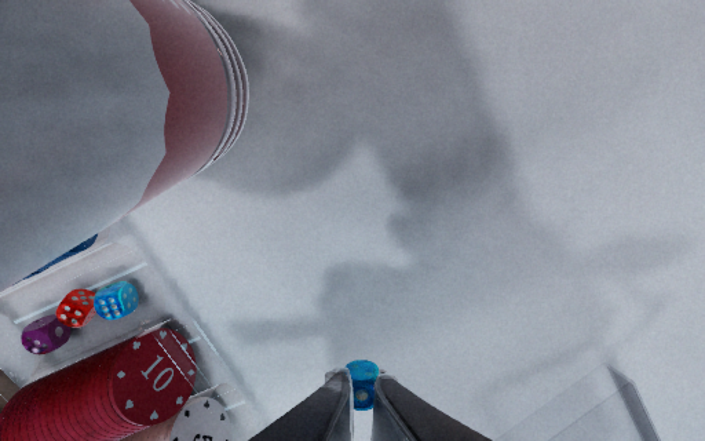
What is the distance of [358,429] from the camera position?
0.210 meters

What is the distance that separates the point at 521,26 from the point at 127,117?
14.5 cm

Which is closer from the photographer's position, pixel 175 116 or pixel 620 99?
pixel 175 116

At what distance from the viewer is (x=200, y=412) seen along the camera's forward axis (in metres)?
0.184

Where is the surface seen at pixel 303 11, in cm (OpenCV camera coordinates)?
(-1.8, -7.7, 14.4)

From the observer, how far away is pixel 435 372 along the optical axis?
20.0cm

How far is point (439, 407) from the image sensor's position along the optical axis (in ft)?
0.680

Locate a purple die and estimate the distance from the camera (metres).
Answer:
(48,328), 0.168 metres

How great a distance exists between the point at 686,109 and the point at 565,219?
0.211 ft

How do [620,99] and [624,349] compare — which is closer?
[620,99]

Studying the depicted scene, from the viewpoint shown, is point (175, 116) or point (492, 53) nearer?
point (175, 116)

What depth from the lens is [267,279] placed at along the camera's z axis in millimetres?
179

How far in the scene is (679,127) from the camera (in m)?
0.164

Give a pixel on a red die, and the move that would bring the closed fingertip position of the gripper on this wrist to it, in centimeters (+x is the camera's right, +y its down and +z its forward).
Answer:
(70, 308), offset (-12.2, -2.2, 2.3)

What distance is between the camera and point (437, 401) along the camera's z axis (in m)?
0.206

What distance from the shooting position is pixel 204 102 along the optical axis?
96 millimetres

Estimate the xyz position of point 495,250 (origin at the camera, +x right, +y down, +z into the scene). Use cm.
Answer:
(6.5, 1.4, 17.9)

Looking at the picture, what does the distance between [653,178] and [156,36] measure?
0.196 m

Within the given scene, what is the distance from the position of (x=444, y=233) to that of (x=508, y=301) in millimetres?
49
